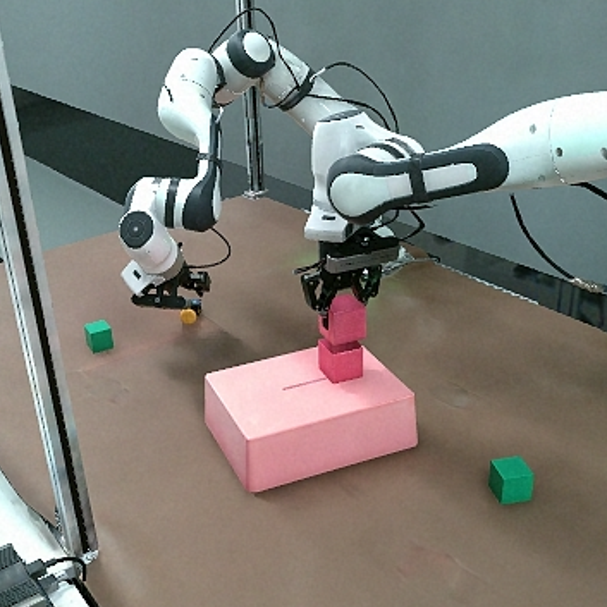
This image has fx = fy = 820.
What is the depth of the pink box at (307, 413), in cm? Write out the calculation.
True size ≈ 34.7 cm
Opposite edges: (215, 437), (408, 388)
Size in the image = sqrt((408 - 215)^2 + (437 - 388)^2) = 199 px
Distance = focal length * true size / size in the image = 820 * 34.7 / 199 = 143.0 cm
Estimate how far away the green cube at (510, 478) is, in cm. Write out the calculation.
True size ≈ 7.2 cm
Opposite edges: (510, 457), (510, 503)
Size in the image = 503 - 457 = 46 px
Distance = focal length * true size / size in the image = 820 * 7.2 / 46 = 128.3 cm
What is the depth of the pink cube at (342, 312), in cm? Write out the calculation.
True size ≈ 8.4 cm
Opposite edges: (342, 295), (342, 343)
Size in the image = 343 - 295 = 48 px
Distance = focal length * true size / size in the image = 820 * 8.4 / 48 = 143.5 cm
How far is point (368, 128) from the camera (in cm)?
120.7
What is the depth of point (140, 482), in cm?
139.3
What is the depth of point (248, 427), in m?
1.330
